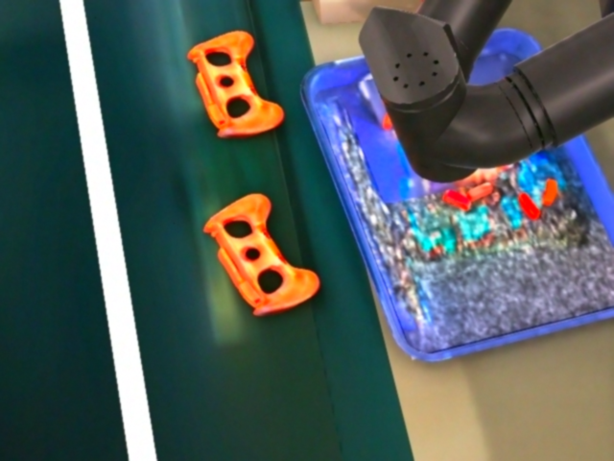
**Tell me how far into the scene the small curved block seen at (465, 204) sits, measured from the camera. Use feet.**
About 5.7 feet.

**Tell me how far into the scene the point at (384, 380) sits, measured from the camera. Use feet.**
About 5.4 feet.

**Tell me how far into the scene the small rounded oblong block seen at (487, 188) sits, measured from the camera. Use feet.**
About 5.8 feet.

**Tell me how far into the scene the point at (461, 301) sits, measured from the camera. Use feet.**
About 5.5 feet.

